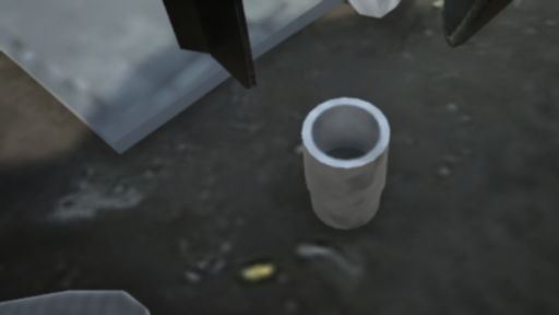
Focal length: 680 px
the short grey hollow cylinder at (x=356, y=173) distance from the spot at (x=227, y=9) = 102 mm
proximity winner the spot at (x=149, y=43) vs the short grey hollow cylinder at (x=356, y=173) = The short grey hollow cylinder at (x=356, y=173)
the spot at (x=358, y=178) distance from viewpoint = 208 mm
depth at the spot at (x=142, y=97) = 268 mm
